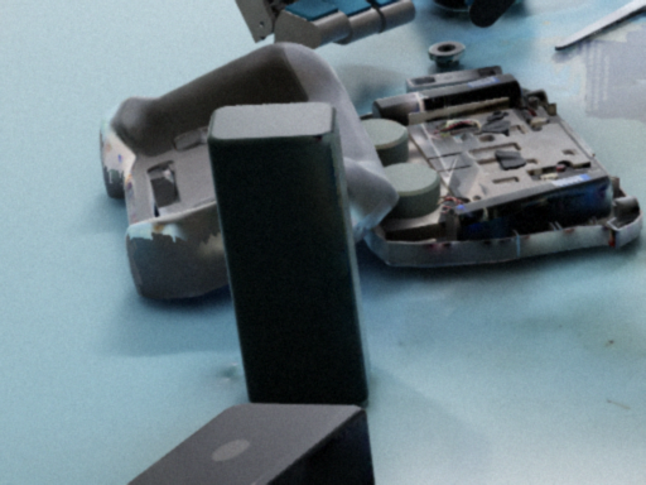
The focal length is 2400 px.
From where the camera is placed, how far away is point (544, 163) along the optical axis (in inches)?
43.43

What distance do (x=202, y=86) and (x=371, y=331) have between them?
0.20 m

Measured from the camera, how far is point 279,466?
820mm

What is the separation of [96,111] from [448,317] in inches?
12.14

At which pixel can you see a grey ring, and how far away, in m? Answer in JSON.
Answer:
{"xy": [447, 54], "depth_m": 1.252}

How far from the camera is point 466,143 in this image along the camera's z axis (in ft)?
3.70

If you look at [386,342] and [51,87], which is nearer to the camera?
[386,342]

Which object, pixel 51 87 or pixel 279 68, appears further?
pixel 51 87

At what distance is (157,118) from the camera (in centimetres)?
115.3

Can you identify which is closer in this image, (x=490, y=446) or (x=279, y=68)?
(x=490, y=446)

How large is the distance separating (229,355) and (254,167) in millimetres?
123

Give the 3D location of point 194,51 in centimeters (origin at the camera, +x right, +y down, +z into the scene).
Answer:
(-7.0, -10.5, 131.7)

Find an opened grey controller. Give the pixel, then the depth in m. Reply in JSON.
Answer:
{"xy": [481, 169], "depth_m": 1.102}

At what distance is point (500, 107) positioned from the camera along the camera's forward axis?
3.793 feet

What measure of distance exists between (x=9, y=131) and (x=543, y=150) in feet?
0.97

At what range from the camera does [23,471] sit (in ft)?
3.11

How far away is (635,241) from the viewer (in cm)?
106.5

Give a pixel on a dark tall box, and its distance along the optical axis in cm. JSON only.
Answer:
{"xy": [304, 364], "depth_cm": 95.6}

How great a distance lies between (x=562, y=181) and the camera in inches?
41.75

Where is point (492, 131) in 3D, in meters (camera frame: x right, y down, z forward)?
(0.080, -0.052, 1.134)

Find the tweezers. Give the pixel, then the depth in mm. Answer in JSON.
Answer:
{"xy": [634, 10], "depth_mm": 1291}
